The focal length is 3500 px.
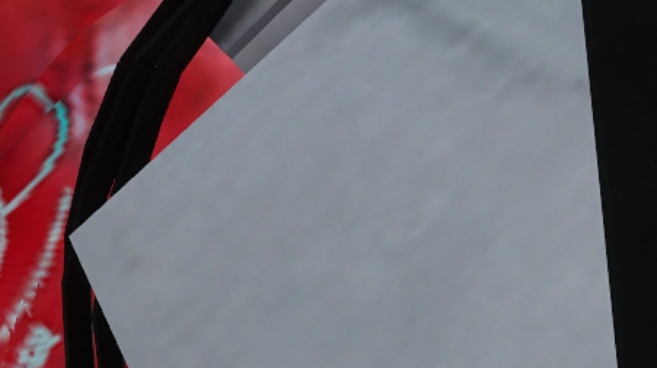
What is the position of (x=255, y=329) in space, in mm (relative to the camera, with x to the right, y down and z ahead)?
(-10, 20, 471)

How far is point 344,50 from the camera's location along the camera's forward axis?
499 millimetres

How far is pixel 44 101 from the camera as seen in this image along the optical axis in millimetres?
1744

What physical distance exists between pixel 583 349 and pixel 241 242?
0.221 ft

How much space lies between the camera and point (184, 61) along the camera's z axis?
20.84 inches

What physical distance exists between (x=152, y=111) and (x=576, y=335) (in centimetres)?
11.3

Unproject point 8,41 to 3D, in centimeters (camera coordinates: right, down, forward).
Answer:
(-16.2, -7.2, 176.9)

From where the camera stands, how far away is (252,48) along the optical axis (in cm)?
52.7

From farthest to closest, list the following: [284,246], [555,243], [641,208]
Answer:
[284,246] → [555,243] → [641,208]

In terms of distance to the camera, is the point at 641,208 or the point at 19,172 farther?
the point at 19,172

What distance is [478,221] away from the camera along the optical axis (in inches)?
18.16

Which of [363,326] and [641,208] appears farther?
[363,326]

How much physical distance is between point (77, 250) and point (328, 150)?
42 millimetres

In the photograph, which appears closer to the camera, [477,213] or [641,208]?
[641,208]

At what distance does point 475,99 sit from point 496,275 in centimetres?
3.4

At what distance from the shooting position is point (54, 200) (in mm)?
1699

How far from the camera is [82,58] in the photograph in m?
1.75

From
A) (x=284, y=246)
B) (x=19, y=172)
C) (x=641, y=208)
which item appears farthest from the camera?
(x=19, y=172)

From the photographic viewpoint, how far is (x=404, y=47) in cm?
49.3

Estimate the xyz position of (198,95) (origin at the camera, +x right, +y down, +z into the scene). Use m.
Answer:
(-0.064, -0.044, 1.720)

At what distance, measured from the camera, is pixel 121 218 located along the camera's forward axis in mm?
502

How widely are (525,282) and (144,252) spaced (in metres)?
0.07
